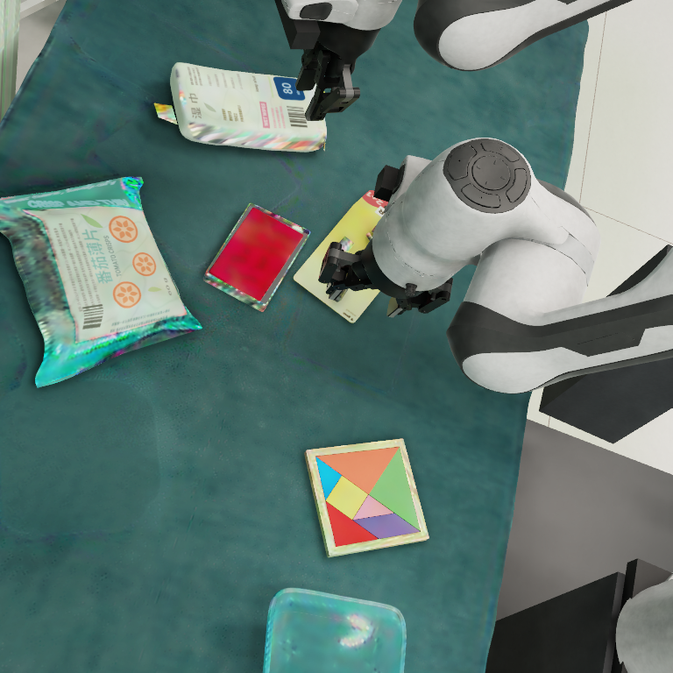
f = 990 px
Input: How far apart are the point at 356,424 and the red box near 254,267 in real space, point to point (centimeters)?
Output: Around 21.8 cm.
Input: How far apart are the wooden tangram puzzle near 400,443 and the point at 286,136 in real space, point to point (centimeters)?
Output: Around 40.9 cm.
Input: How far apart are the point at 473,74 and the point at 126,145 in real space, point to point (centimeters)?
Output: Around 53.1 cm.
Input: How far apart are the point at 173,171 and the point at 84,396 in real space, point to point (centimeters)?
Output: Around 31.4 cm.
Input: Is it the red box near 254,267 or the point at 473,74 that's farther from the camera?
Output: The point at 473,74 is further away.
Input: What's the distance from my viewpoint to the point at 356,424 (centimeters)?
Output: It's about 113.5 cm away.
Input: how about the wooden tangram puzzle near 400,443, is it farther than 260 cm from the camera
Yes or no?
Output: no
Input: Which has the larger depth value, the point at 84,396 or the point at 286,136?
Output: The point at 286,136 is deeper.
